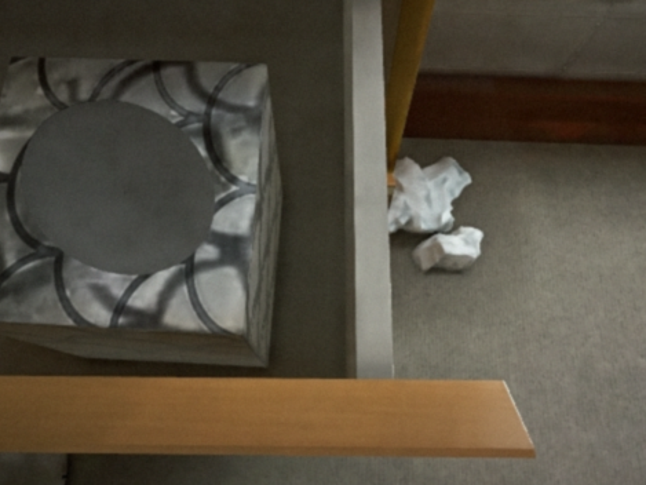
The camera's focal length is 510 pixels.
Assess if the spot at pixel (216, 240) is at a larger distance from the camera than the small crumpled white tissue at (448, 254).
nope
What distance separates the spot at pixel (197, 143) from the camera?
approx. 201 millimetres
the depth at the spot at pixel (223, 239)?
approx. 190 millimetres
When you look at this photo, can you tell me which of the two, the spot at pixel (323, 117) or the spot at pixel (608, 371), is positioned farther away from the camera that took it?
the spot at pixel (608, 371)
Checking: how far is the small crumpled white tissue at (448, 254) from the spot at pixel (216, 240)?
approx. 694 millimetres
